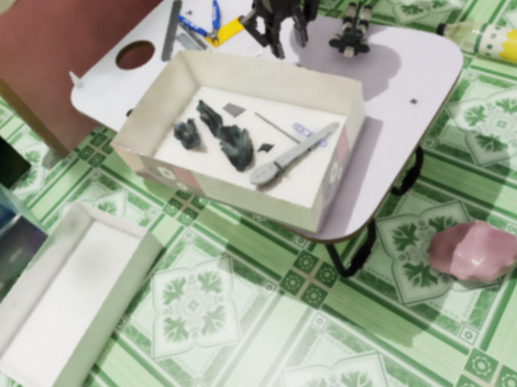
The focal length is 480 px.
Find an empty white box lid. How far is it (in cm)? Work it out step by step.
Position in the image: (80, 275)
Edge pixels: (26, 267), (115, 328)
Span in pixels = √((115 - 26)² + (328 - 267)²) = 108 px
Actual span ≈ 21.3 cm
Depth = focal length · actual span / span in pixels = 480 · 21.3 / 108 = 94.7 cm
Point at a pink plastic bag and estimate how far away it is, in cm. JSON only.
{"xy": [477, 250], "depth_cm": 74.9}
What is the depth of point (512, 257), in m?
0.732
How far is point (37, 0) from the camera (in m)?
0.967
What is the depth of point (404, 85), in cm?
71.2
